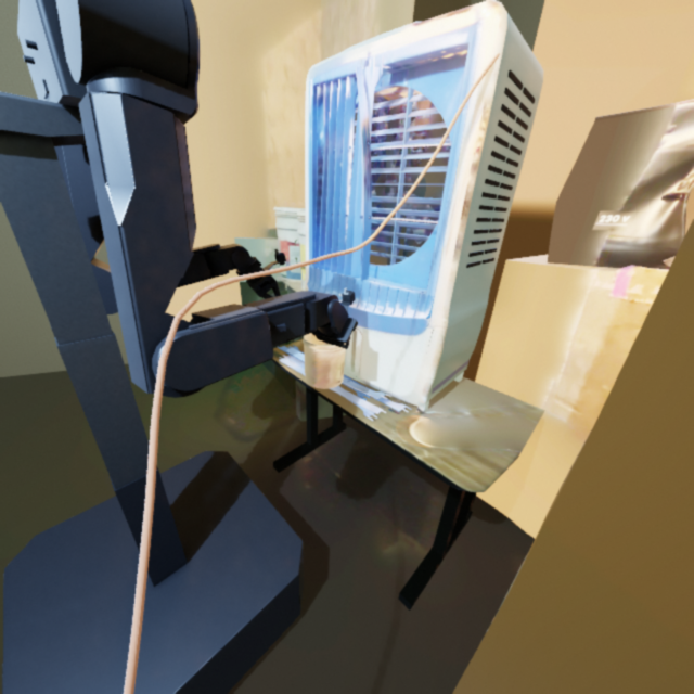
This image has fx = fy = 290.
For this photo, is the beige power cord at (137, 624) or the spot at pixel (138, 273) closer to the camera?
[A] the spot at pixel (138, 273)
[B] the beige power cord at (137, 624)
Answer: B
Let me know the depth of the spot at pixel (180, 468).
[A] 0.55 m
[B] 0.28 m
[C] 1.08 m
[D] 0.15 m
Answer: C
The dark bag at (635, 152) is how far from the camera?
[A] 0.73 m
[B] 1.30 m
Answer: A
What's the camera depth reading for the spot at pixel (222, 675)?
[A] 0.69 m
[B] 0.41 m
Answer: A
Next: depth of the spot at pixel (563, 211) minus depth of the spot at pixel (474, 140).
[A] 0.16 m
[B] 0.41 m
[C] 0.26 m
Answer: C
